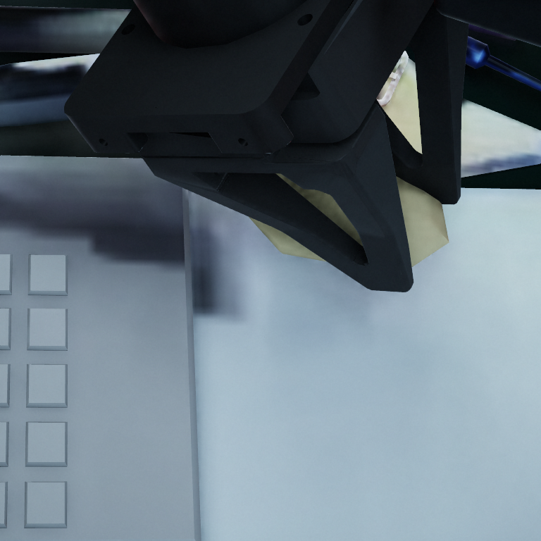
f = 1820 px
the spot at pixel column 367, row 474 depth value = 51.4 centimetres
the spot at pixel column 13, row 208 or the spot at pixel column 474, row 8 in front = the spot at pixel column 474, row 8
range to the spot at pixel column 58, row 191 = 54.2 centimetres
the spot at pixel column 53, row 360 camera depth = 51.3 centimetres
the spot at pixel column 342, row 487 range from camera = 51.1 centimetres
